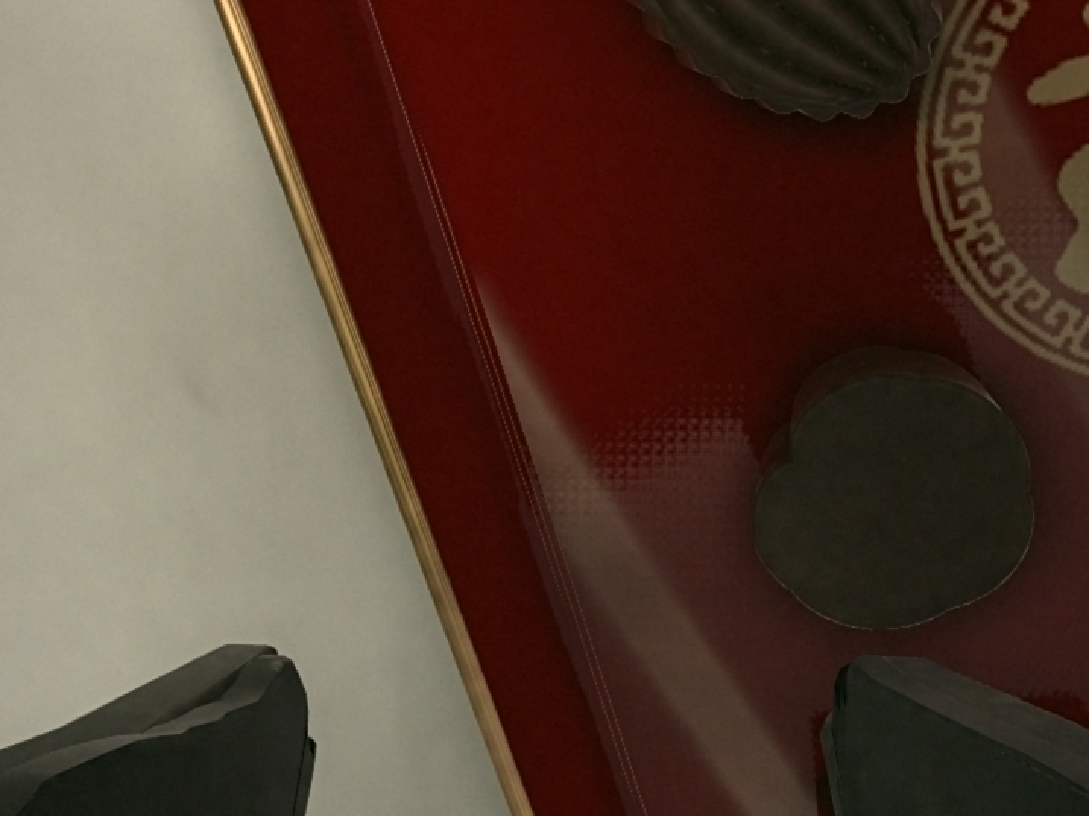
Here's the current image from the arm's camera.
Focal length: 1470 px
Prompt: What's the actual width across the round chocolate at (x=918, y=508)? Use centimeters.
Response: 2.7 centimeters.

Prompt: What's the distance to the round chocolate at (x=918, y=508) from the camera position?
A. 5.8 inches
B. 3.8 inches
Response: A. 5.8 inches

